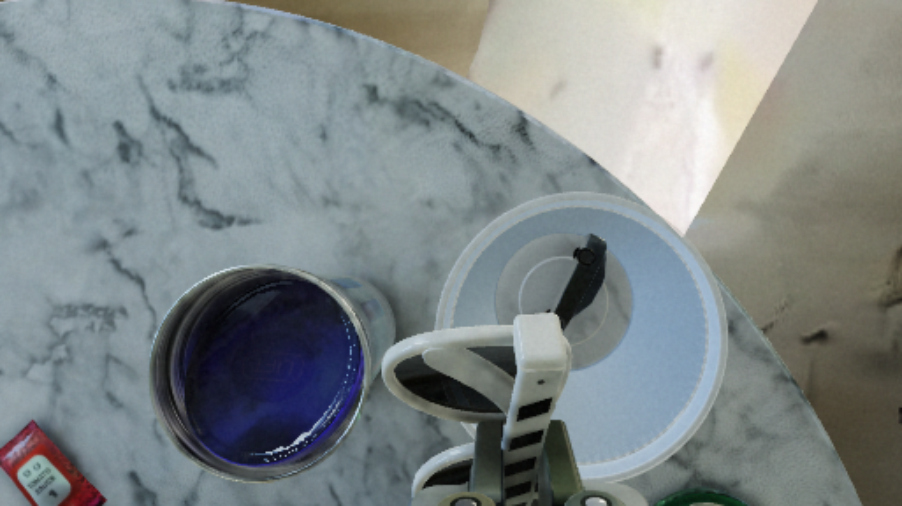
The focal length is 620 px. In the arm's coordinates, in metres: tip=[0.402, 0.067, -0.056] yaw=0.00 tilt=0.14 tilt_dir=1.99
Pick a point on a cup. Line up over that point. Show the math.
Cup: pixel (167, 361)
Going straight down, the gripper lands at: (523, 438)
Gap right in the image ~ -0.163 m
Gap up in the image ~ -0.001 m
Image right, in the arm's axes = (cos(yaw), sin(yaw)) = (cos(0.00), sin(0.00)) = (1.000, 0.000)
Image up, in the arm's axes = (-sin(yaw), cos(yaw)) = (0.000, 1.000)
Move = gap right * image right + gap up * image up = -0.163 * (1.000, 0.000) + (-0.001) * (0.000, 1.000) = (-0.163, -0.001) m
New position = tip + move = (0.402, 0.067) + (-0.163, -0.001) = (0.239, 0.066) m
Length of the move = sqrt((-0.163)**2 + (-0.001)**2) = 0.163 m
Lined up already (within 0.02 m)? 0.163 >= 0.02, so no
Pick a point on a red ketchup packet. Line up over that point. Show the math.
Red ketchup packet: pixel (44, 485)
Going straight down, the gripper lands at: (523, 438)
Gap right in the image ~ -0.306 m
Gap up in the image ~ -0.102 m
Image right, in the arm's axes = (cos(yaw), sin(yaw)) = (cos(0.00), sin(0.00)) = (1.000, 0.000)
Image up, in the arm's axes = (-sin(yaw), cos(yaw)) = (0.000, 1.000)
Move = gap right * image right + gap up * image up = -0.306 * (1.000, 0.000) + (-0.102) * (0.000, 1.000) = (-0.306, -0.102) m
New position = tip + move = (0.402, 0.067) + (-0.306, -0.102) = (0.096, -0.035) m
Length of the move = sqrt((-0.306)**2 + (-0.102)**2) = 0.323 m
Lined up already (within 0.02 m)? 0.323 >= 0.02, so no
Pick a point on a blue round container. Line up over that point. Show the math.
Blue round container: pixel (254, 387)
Going straight down, the gripper lands at: (523, 438)
Gap right in the image ~ -0.124 m
Gap up in the image ~ -0.013 m (measured parallel to the ground, though from here the point appears above the landing spot)
Image right, in the arm's axes = (cos(yaw), sin(yaw)) = (cos(0.00), sin(0.00)) = (1.000, 0.000)
Image up, in the arm's axes = (-sin(yaw), cos(yaw)) = (0.000, 1.000)
Move = gap right * image right + gap up * image up = -0.124 * (1.000, 0.000) + (-0.013) * (0.000, 1.000) = (-0.124, -0.013) m
New position = tip + move = (0.402, 0.067) + (-0.124, -0.013) = (0.278, 0.054) m
Length of the move = sqrt((-0.124)**2 + (-0.013)**2) = 0.125 m
Lined up already (within 0.02 m)? 0.125 >= 0.02, so no
